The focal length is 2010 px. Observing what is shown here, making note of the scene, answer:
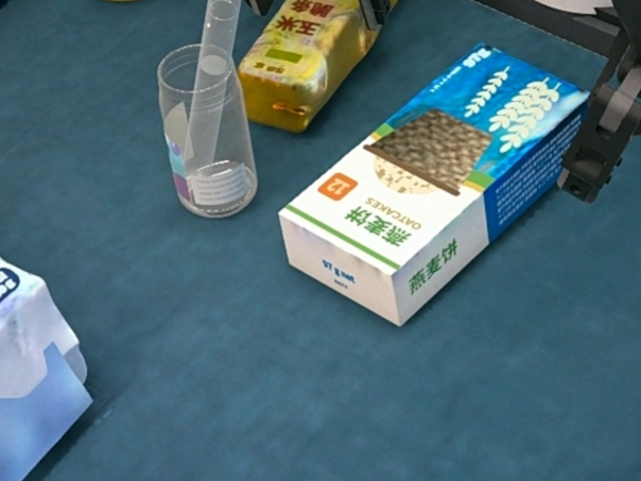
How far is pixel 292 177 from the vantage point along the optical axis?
4.574 feet

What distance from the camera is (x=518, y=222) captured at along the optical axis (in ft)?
4.395

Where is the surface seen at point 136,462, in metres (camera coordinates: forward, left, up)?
(1.224, 0.112, -0.135)

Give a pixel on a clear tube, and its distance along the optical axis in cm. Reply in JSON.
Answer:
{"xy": [213, 43], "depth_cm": 127.4}

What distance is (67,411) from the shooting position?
122.9 cm

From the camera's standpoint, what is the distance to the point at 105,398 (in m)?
1.264

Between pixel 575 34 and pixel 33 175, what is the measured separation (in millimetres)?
416

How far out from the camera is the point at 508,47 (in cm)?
147.3

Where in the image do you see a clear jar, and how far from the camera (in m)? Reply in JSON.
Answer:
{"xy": [204, 123], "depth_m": 1.306}

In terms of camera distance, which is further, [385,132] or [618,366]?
[385,132]

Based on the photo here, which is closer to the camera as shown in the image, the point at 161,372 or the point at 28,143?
the point at 161,372

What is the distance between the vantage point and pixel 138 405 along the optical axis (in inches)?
49.49

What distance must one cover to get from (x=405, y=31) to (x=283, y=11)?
105 millimetres

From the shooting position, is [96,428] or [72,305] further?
[72,305]

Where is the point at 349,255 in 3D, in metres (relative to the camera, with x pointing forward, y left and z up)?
(1.266, -0.018, -0.009)

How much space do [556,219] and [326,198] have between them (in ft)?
0.520

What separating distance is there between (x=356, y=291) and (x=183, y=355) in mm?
118

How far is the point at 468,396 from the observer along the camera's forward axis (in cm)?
123.4

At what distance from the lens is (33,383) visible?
47.56 inches
